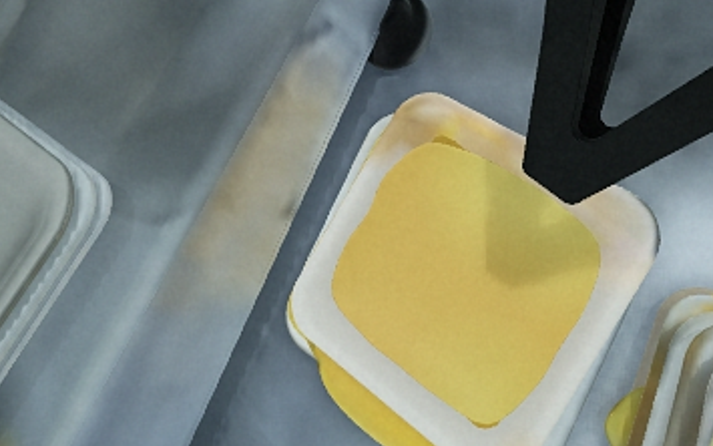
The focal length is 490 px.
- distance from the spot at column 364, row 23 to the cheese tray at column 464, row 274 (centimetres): 12.4
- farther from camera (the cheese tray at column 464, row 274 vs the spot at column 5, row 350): cheese tray at column 464, row 274
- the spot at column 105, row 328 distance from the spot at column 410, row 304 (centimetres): 12.1
